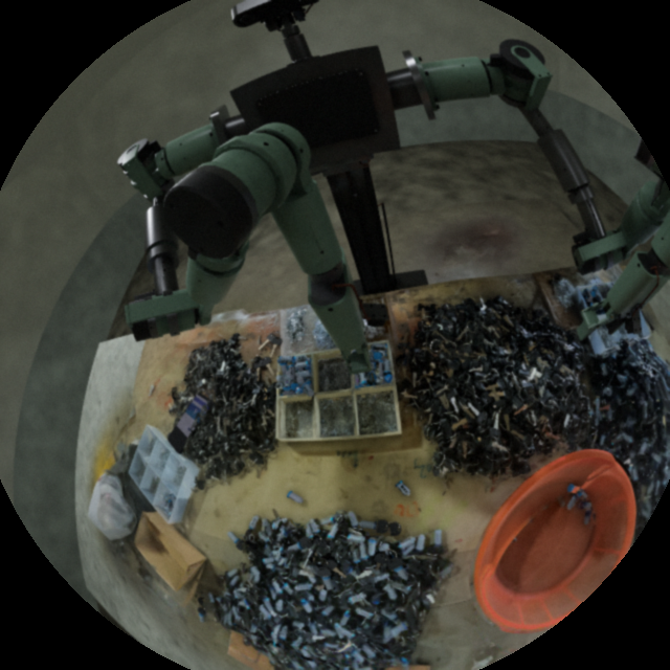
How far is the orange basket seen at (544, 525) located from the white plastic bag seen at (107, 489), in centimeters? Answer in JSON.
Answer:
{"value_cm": 104.6}
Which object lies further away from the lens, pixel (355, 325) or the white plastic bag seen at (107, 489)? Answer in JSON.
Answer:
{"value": "white plastic bag seen at (107, 489)"}
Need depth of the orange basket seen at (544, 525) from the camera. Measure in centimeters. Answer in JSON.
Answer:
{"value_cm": 25.1}
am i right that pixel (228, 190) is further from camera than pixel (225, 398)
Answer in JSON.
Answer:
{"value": false}
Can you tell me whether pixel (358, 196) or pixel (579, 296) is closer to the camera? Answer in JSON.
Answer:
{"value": "pixel (579, 296)"}
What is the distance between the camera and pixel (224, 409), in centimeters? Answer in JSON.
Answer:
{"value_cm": 52.3}
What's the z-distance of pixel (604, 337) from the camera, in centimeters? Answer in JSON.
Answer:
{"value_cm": 35.7}
